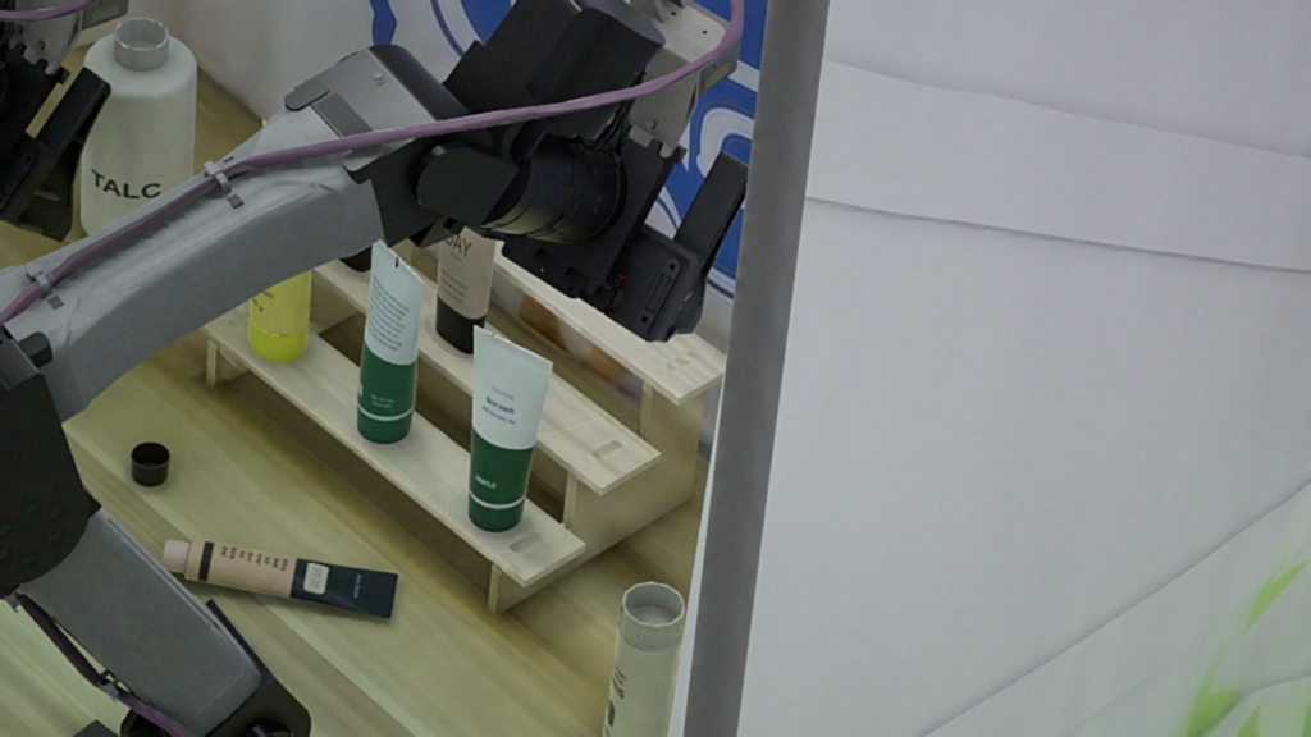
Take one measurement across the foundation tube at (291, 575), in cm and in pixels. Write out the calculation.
Physical size ≈ 13.4 cm
Opposite edges: (163, 551), (394, 596)
Apparent size = √((394 − 163)² + (596 − 551)²) = 235 px
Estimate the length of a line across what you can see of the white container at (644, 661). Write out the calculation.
Physical size ≈ 3.4 cm
Opposite edges: (614, 657), (675, 666)
Apparent size = √((675 − 614)² + (666 − 657)²) = 62 px
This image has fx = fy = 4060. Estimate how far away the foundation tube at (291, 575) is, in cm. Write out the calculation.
Depth = focal length × physical size / apparent size = 4060 × 13.4 / 235 = 231.5 cm
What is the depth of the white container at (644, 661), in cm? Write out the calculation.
Depth = focal length × physical size / apparent size = 4060 × 3.4 / 62 = 222.6 cm
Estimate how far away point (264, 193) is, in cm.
185.5
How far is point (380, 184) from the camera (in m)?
1.869
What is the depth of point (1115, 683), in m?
1.875
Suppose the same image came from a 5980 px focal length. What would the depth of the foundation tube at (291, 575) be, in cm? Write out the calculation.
Depth = focal length × physical size / apparent size = 5980 × 13.4 / 235 = 341.0 cm
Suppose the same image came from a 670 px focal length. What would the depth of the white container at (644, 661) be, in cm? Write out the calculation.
Depth = focal length × physical size / apparent size = 670 × 3.4 / 62 = 36.7 cm
